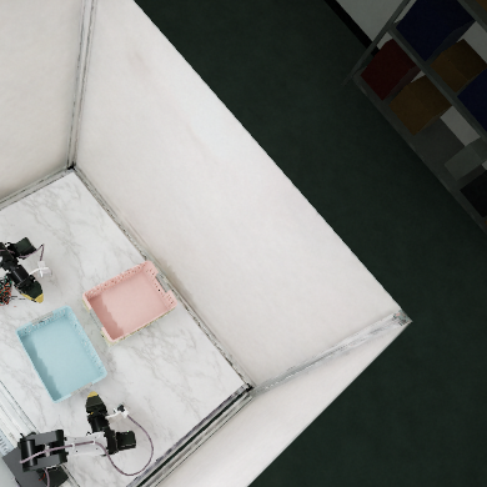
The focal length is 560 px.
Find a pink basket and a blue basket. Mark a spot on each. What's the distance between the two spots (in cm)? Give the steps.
Pink basket: at (126, 315), depth ≈ 209.7 cm
Blue basket: at (54, 367), depth ≈ 199.2 cm
Difference across the image ≈ 30.5 cm
Depth difference = 209.7 - 199.2 = 10.5 cm
Total distance = √(difference across the image² + depth difference²) = √(30.5² + 10.5²) = 32.3 cm
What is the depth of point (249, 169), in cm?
147.9
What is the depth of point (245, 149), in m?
1.445
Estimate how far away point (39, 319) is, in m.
1.957
